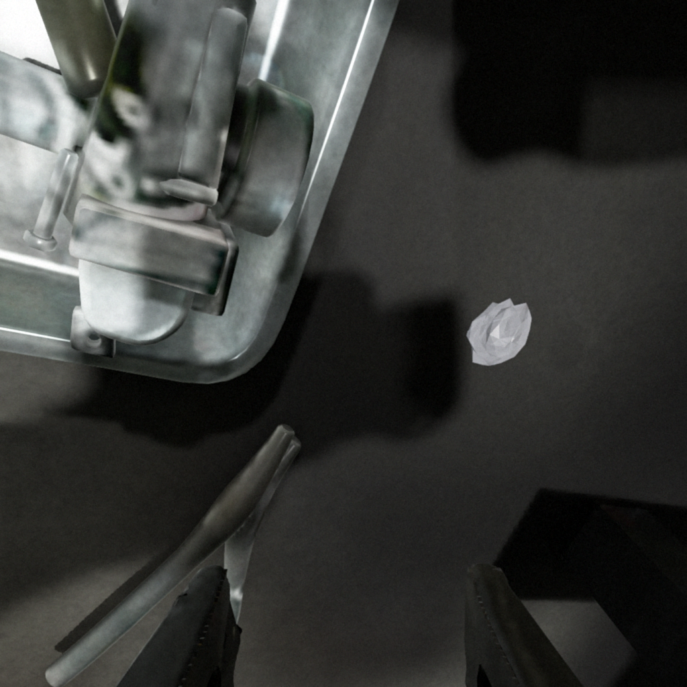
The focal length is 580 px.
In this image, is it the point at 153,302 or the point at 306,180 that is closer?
the point at 153,302

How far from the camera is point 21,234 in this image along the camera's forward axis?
0.641ft

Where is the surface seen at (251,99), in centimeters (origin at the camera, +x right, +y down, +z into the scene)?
(-2.6, -6.8, 16.3)

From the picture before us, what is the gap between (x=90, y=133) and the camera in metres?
0.151

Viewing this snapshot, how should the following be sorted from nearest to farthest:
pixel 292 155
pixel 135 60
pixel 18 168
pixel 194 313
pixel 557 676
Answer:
1. pixel 557 676
2. pixel 135 60
3. pixel 292 155
4. pixel 18 168
5. pixel 194 313

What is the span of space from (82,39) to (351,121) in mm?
78

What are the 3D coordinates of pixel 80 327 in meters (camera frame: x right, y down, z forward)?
(-0.080, -0.005, 0.178)

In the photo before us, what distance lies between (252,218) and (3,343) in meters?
0.089

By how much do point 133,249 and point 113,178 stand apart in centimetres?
1.8

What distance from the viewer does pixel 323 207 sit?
0.635 ft

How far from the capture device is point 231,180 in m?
0.164

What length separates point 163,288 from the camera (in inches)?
6.58

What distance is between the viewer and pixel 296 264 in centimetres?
20.0

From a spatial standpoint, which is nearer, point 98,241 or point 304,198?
point 98,241

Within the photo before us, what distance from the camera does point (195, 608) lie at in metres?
0.085

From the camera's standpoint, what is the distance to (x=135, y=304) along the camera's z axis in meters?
0.167

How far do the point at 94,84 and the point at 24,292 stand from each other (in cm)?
8.0
